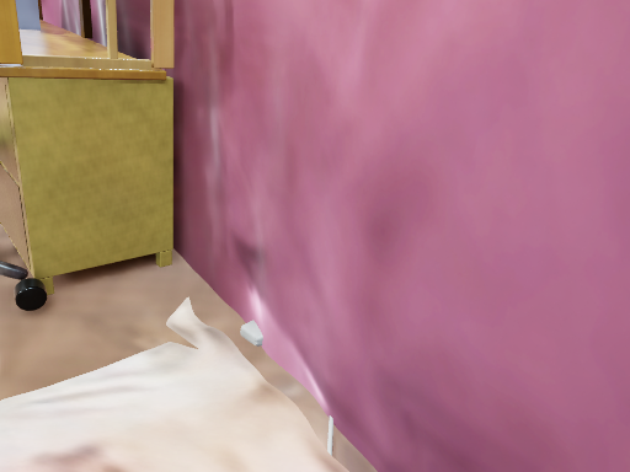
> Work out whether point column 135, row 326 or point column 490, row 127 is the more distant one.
point column 135, row 326
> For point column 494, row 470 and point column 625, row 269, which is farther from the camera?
point column 494, row 470
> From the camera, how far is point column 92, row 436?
284 millimetres
